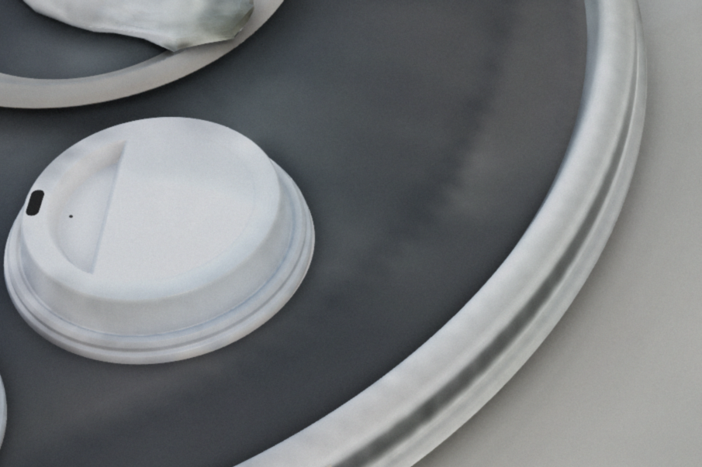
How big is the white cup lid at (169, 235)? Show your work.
Actual size ≈ 9.1 cm
Opposite edges: (7, 290), (301, 192)
Size in pixels = √((301 − 7)² + (290 − 192)²) = 310 px
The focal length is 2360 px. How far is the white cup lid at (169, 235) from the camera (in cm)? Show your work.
Depth = focal length × actual size ÷ size in pixels = 2360 × 9.1 ÷ 310 = 69.3 cm
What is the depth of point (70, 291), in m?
0.669
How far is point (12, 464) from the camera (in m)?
0.647
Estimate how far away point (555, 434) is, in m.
0.663
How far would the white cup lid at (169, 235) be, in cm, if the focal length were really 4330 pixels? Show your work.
Depth = focal length × actual size ÷ size in pixels = 4330 × 9.1 ÷ 310 = 127.1 cm
